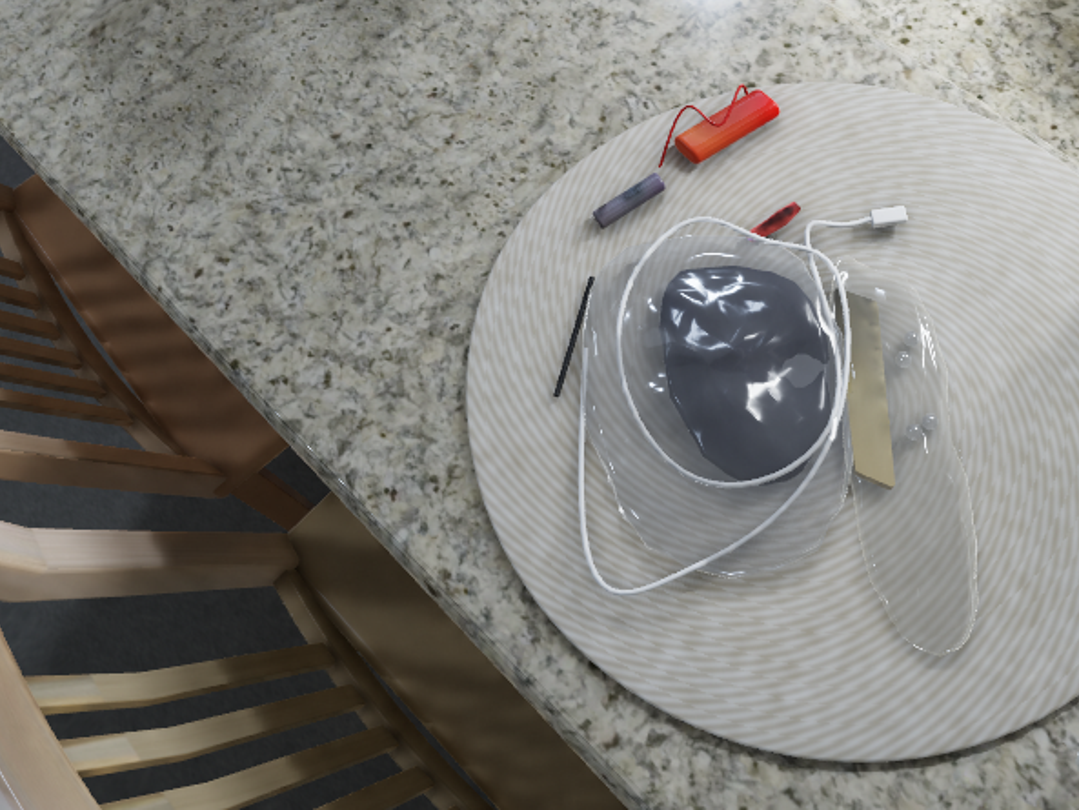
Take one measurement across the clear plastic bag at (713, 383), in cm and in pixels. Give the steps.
Actual size ≈ 21.7 cm
Opposite edges: (703, 237), (728, 578)
Size in pixels = √((728 - 703)² + (578 - 237)²) = 342 px
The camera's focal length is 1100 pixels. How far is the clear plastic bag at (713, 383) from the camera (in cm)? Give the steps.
Distance = focal length · actual size / size in pixels = 1100 · 21.7 / 342 = 69.8 cm
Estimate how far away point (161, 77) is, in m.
0.859
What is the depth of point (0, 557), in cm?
68.8
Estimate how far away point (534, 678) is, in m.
0.639
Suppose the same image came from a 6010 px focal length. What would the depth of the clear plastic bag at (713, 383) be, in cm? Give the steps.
Distance = focal length · actual size / size in pixels = 6010 · 21.7 / 342 = 381.3 cm
